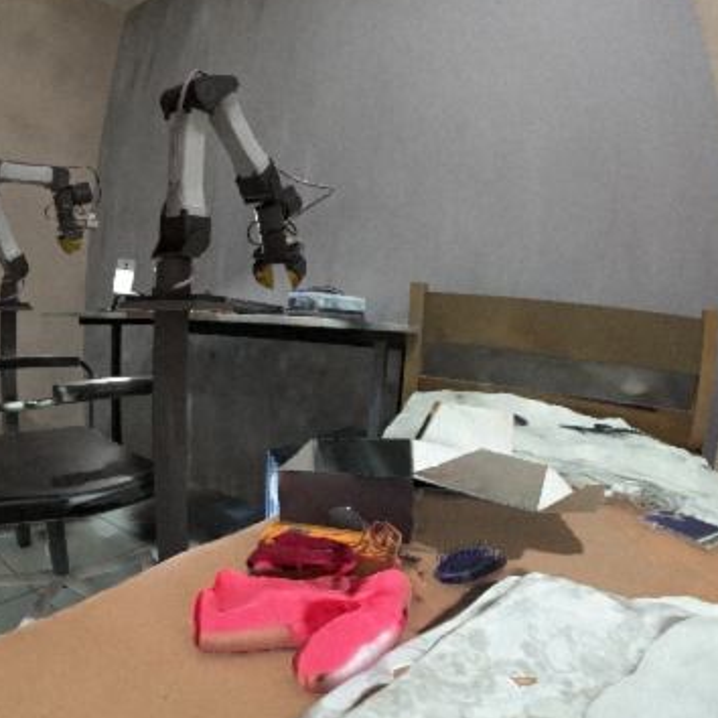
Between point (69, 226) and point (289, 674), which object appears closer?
point (289, 674)

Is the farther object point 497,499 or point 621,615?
point 497,499

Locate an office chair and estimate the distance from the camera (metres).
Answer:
(80,477), 0.800 metres

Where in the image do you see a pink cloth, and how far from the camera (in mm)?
(355,629), 386 mm

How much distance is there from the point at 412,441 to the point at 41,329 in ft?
7.395

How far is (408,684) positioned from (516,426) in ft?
2.685

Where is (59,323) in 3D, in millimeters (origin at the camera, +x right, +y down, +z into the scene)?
(-1656, -226, 2240)

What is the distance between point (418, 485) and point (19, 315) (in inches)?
88.77

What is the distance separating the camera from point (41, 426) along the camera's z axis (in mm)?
2165

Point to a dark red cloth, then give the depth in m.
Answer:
(347, 554), 0.518 m

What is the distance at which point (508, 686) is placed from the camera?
1.061 ft

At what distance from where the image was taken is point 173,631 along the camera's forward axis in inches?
15.04

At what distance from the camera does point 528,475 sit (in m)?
0.557

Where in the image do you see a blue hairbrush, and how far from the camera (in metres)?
(455, 562), 0.527 metres

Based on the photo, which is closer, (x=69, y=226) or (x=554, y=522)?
(x=554, y=522)

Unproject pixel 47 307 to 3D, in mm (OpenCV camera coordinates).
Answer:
(-1687, -314, 2160)

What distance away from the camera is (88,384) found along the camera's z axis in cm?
71.4

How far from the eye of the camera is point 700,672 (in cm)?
26.3

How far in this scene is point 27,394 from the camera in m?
2.079

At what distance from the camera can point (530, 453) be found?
0.971 metres

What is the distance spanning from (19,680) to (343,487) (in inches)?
18.44

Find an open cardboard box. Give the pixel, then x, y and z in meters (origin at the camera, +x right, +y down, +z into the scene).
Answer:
[309, 481], at (-0.068, 0.171, 0.634)
